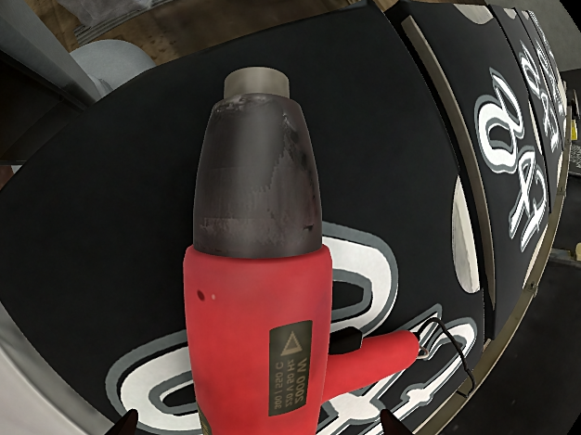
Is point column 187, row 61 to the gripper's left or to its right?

left

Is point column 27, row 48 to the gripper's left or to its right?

left

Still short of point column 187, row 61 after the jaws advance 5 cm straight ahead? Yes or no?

yes

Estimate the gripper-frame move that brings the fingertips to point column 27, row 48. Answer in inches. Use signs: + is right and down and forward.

[-8.4, -8.5, 3.9]

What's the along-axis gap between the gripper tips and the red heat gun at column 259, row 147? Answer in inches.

1.2

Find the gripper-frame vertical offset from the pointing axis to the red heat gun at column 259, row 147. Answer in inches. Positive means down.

-3.8

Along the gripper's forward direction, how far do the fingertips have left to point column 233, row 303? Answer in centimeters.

1.2

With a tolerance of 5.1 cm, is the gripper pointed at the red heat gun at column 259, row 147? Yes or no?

no

